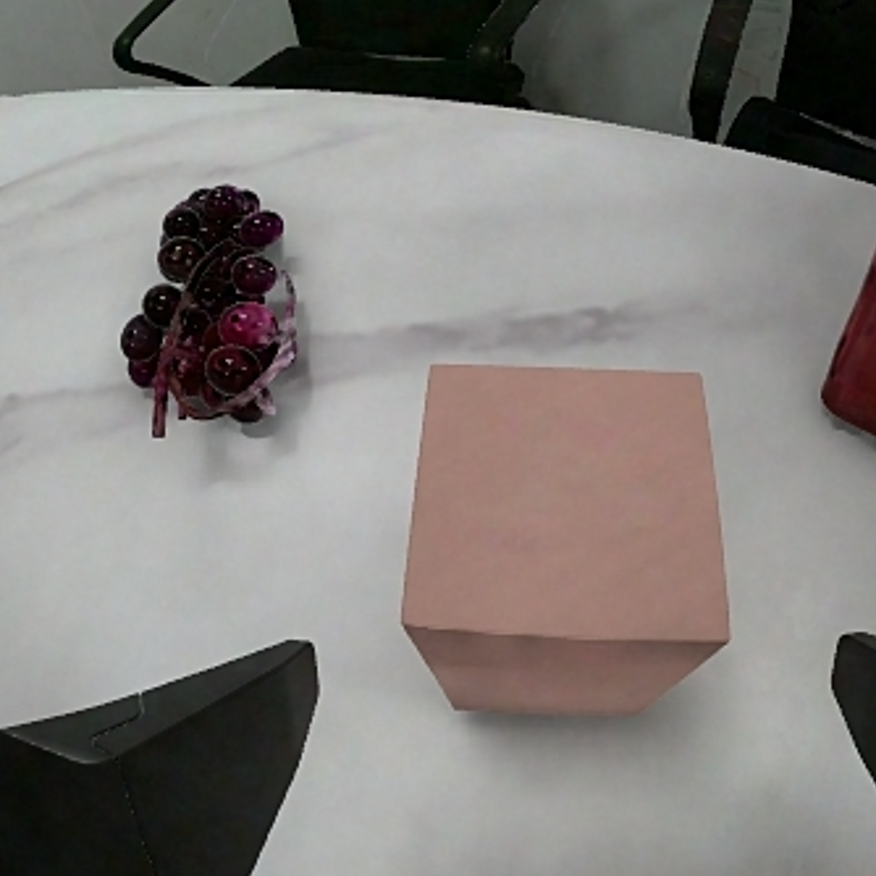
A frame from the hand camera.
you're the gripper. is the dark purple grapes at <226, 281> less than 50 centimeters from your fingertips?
yep
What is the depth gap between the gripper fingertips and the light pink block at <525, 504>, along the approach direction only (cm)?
2.8 centimeters
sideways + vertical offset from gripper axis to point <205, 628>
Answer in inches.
left by 4.8 inches; down by 1.8 inches
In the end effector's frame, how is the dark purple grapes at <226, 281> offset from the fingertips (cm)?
left by 14.4 centimeters; up by 8.1 centimeters; forward by 19.0 centimeters
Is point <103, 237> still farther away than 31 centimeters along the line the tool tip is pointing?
nope
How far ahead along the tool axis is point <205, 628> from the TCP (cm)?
10.5 centimeters
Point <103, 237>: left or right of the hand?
left
